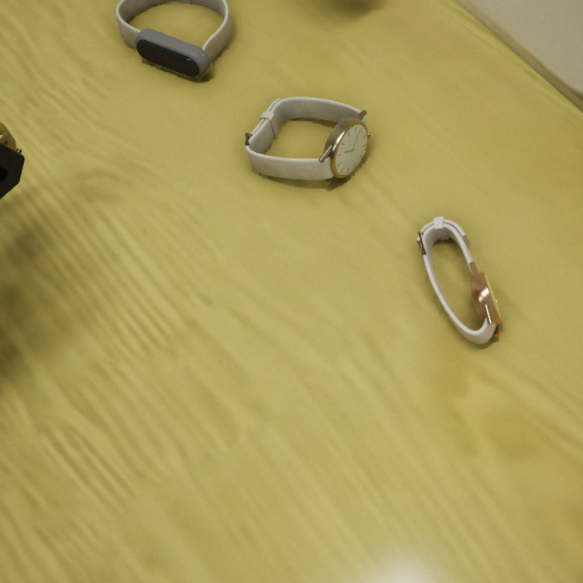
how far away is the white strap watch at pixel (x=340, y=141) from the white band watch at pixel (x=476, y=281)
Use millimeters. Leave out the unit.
106
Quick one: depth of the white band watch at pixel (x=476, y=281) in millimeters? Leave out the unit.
470
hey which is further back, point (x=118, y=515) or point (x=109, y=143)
point (x=109, y=143)
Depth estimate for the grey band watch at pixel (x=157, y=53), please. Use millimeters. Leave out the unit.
572
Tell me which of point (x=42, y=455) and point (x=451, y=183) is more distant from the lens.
point (x=451, y=183)
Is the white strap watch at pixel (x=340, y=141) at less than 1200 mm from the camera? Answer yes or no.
Yes
